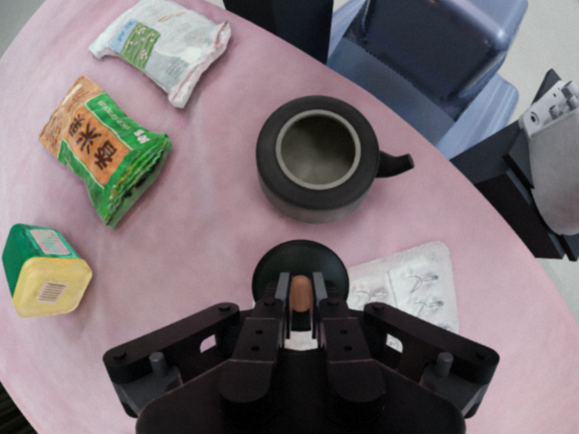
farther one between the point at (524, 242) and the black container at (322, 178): the point at (524, 242)
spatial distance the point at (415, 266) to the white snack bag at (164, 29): 34.4 cm
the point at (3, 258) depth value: 17.7 cm
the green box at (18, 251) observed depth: 16.9 cm
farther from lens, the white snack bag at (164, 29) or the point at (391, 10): the point at (391, 10)
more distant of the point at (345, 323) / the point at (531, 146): the point at (531, 146)
